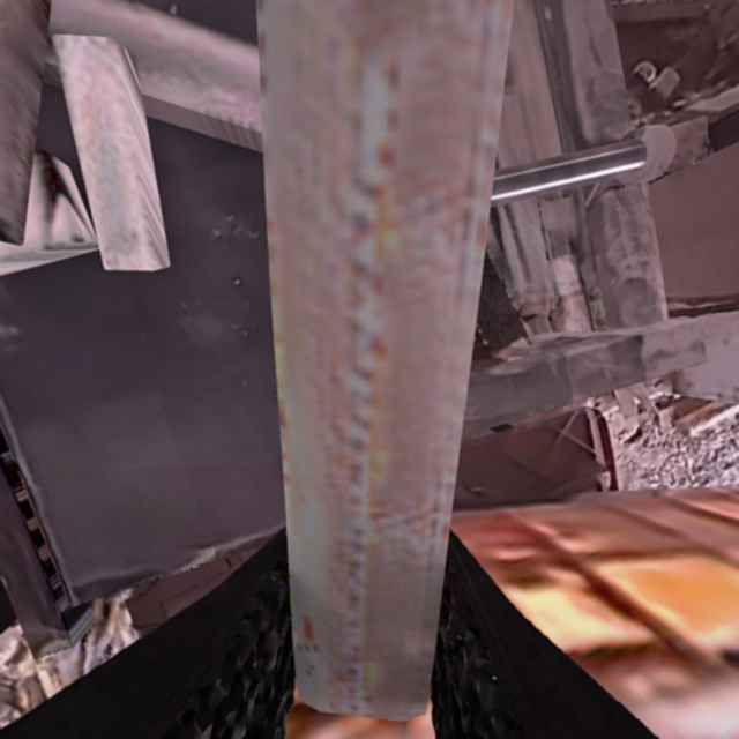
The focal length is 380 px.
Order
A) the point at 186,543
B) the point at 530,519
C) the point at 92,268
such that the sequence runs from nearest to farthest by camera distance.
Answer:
the point at 92,268, the point at 186,543, the point at 530,519

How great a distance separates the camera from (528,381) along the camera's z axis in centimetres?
34.5

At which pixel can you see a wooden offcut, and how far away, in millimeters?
[114, 144], 203 millimeters

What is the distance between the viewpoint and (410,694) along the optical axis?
0.070 m

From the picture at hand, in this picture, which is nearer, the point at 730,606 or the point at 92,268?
the point at 92,268

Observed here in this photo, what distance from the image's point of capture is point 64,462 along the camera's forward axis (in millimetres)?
255

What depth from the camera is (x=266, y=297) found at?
26.4 centimetres

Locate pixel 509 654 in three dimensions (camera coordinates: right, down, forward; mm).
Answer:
(17, 34, 45)

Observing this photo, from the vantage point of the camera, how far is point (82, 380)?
25.2 centimetres

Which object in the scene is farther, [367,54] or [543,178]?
[543,178]

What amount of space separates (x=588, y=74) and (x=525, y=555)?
0.486 m

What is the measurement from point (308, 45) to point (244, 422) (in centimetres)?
25.6

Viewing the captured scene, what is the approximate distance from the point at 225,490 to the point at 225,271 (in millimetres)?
155

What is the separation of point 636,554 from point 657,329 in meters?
0.228

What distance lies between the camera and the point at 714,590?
0.323 meters

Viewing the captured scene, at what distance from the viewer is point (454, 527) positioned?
444 millimetres

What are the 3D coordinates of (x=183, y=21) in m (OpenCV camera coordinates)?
(-0.107, -0.199, 0.215)

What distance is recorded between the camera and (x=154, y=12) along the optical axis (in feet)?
0.698
